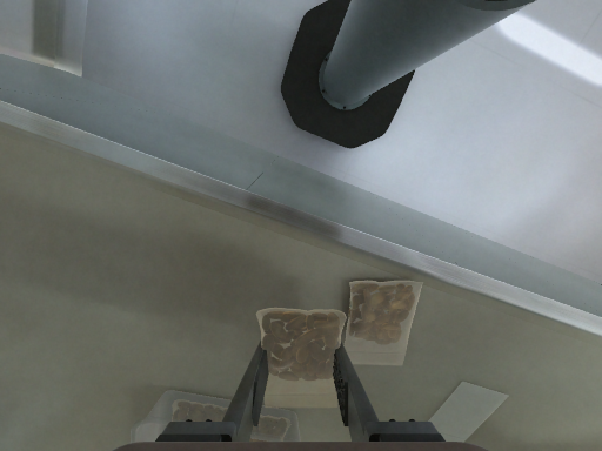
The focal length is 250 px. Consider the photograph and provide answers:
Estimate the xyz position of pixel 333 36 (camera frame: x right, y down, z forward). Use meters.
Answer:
(0.113, -0.660, 0.875)

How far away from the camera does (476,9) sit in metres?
0.225

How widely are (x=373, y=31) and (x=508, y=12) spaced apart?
6.76 inches

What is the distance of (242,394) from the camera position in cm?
12.4

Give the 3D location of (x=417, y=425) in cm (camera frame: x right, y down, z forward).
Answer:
(4.6, 7.8, 9.8)

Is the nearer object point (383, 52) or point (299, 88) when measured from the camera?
point (383, 52)

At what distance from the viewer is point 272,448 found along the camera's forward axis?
8.1 cm

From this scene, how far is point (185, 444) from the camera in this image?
83 millimetres

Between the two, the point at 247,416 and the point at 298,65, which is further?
the point at 298,65

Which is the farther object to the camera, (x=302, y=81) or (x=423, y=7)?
(x=302, y=81)

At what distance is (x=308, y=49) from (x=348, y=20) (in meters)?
0.523

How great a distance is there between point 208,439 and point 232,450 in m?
0.017

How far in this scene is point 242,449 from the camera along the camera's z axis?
8.1cm

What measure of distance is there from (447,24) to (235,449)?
1.225 ft

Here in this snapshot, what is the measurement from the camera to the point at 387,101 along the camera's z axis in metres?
0.945

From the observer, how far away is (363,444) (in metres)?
0.083

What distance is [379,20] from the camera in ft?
1.069
